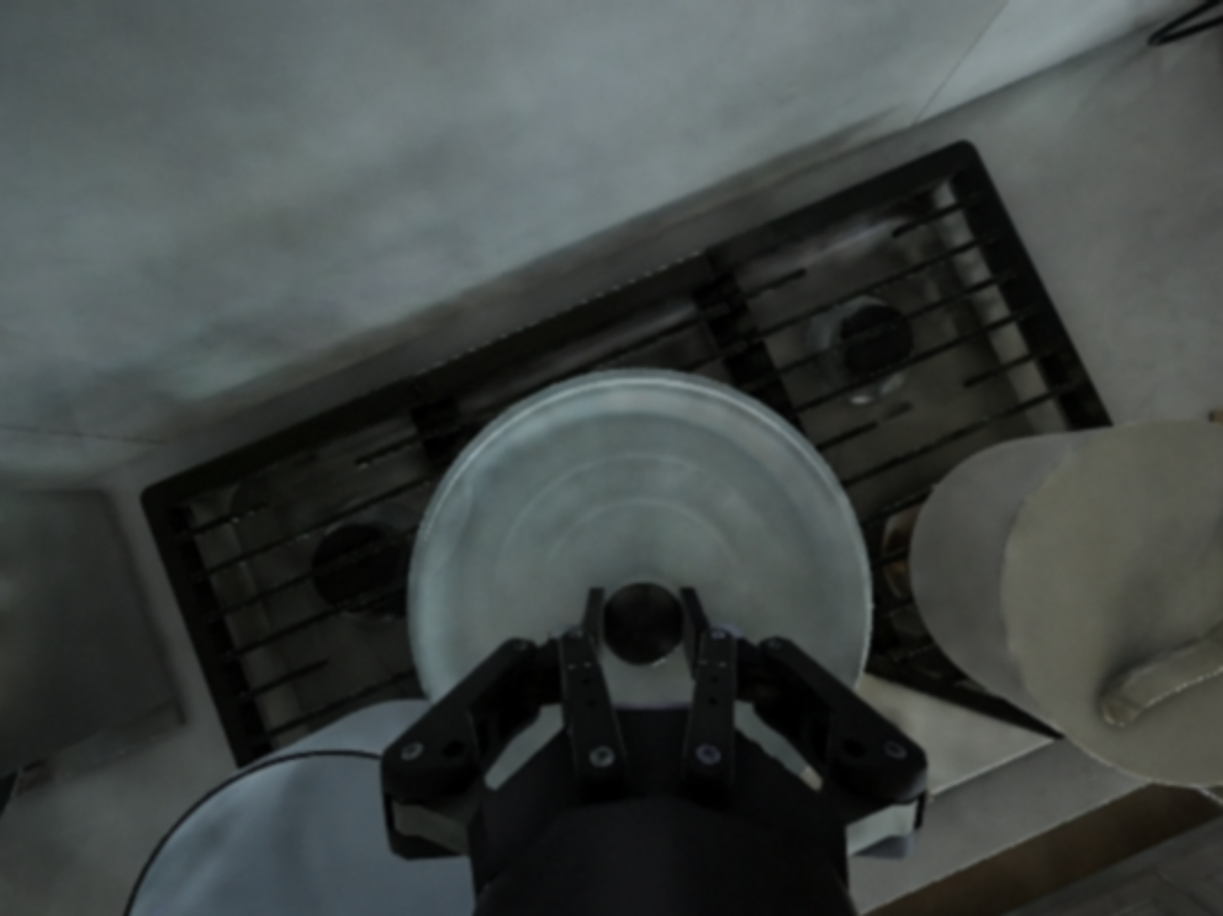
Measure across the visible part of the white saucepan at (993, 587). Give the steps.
True span ≈ 16.6 cm
Opposite edges: (977, 681), (1019, 438)
Apparent span = √((1019 - 977)² + (681 - 438)²) = 247 px
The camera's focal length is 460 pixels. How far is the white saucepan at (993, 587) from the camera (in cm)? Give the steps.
Distance from the camera = focal length · true span / apparent span = 460 · 16.6 / 247 = 30.9 cm
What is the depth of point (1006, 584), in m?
0.259
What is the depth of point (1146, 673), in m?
0.245
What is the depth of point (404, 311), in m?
0.388
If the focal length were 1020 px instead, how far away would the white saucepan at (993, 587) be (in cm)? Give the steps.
Distance from the camera = focal length · true span / apparent span = 1020 · 16.6 / 247 = 68.6 cm
